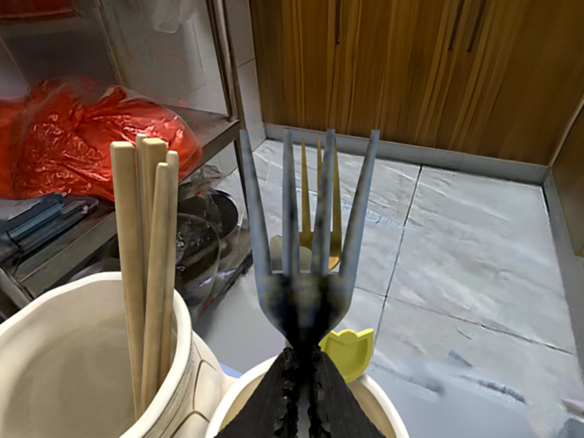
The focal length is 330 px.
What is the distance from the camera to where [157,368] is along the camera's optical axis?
15.1 cm

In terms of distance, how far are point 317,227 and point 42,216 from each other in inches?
21.56

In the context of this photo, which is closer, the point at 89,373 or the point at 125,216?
the point at 125,216

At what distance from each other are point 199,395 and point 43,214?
47.0cm

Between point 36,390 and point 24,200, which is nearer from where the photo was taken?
point 36,390

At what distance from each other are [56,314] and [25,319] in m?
0.011

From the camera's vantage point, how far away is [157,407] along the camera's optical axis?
109mm

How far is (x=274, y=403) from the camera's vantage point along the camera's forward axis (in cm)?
6.1

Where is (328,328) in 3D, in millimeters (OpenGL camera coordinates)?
(10, -29, -87)

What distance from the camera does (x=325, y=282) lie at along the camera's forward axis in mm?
79

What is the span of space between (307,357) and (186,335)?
60mm

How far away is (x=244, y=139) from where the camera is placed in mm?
44

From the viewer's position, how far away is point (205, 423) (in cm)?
14.1

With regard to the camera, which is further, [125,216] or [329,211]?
[125,216]

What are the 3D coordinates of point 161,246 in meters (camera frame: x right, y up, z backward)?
(-0.047, -0.010, -0.117)

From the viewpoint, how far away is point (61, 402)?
0.174 m

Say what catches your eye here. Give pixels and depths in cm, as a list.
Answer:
- beige chopstick (127, 183): 11.4 cm
- silver fork (286, 295): 8.3 cm

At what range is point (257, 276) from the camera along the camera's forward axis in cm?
7.8
